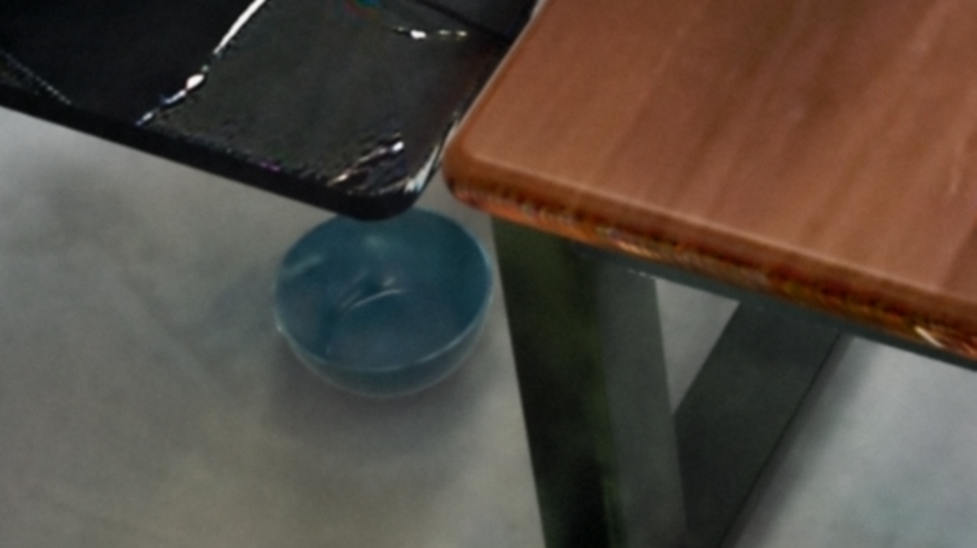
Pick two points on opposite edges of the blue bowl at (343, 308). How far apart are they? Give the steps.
Physical size ≈ 14.1 cm
Edge pixels: (275, 317), (491, 290)
Size in pixels = √((491 - 275)² + (317 - 290)²) = 218 px
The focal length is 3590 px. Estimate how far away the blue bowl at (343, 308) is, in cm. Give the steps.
Distance from the camera = focal length × physical size / size in pixels = 3590 × 14.1 / 218 = 232.2 cm
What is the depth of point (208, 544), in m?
2.26
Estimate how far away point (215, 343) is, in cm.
237.5
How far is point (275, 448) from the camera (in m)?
2.30
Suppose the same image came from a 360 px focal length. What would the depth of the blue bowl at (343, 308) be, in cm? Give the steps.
Distance from the camera = focal length × physical size / size in pixels = 360 × 14.1 / 218 = 23.3 cm
